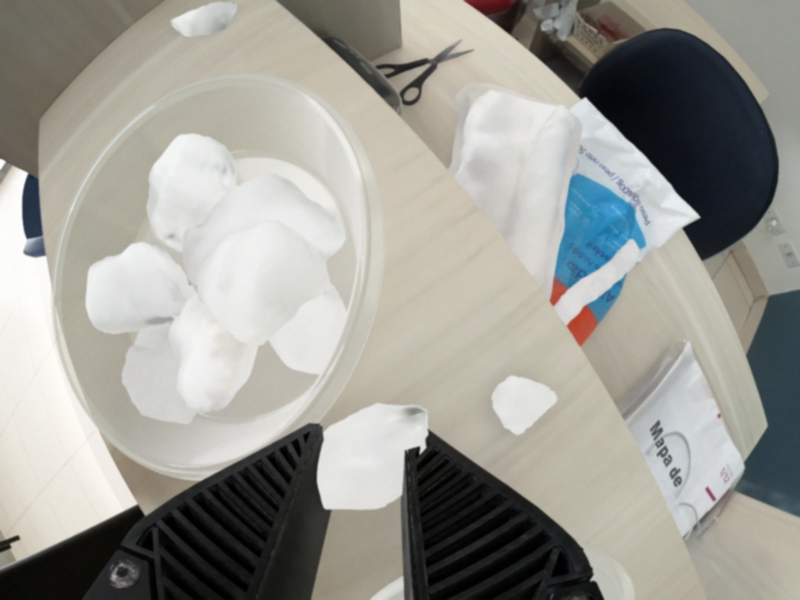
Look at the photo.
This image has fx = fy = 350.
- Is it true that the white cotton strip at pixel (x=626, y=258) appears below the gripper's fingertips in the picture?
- No.
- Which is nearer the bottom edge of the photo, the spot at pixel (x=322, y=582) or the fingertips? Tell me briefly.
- The spot at pixel (x=322, y=582) is closer to the bottom edge than the fingertips.
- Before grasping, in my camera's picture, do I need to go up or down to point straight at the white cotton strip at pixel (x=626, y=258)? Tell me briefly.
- Up from the camera's view.
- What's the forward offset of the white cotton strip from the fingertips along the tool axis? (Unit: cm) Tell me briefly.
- About 29.8 cm.
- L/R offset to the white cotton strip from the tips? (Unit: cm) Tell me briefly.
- Estimate: 28.0 cm to the right.
